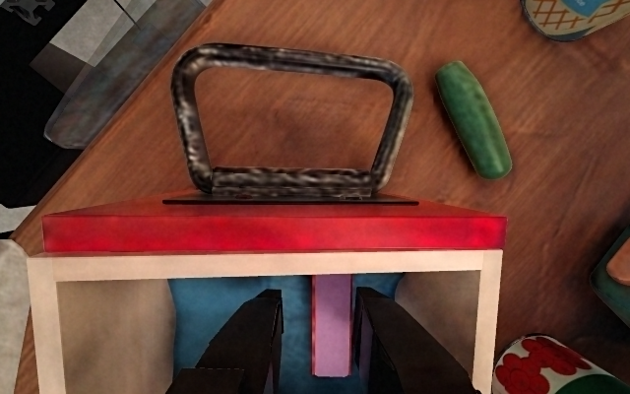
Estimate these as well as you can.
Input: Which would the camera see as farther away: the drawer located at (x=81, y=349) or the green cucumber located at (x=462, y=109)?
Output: The green cucumber
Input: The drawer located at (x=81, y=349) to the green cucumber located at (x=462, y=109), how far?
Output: 7.0 inches
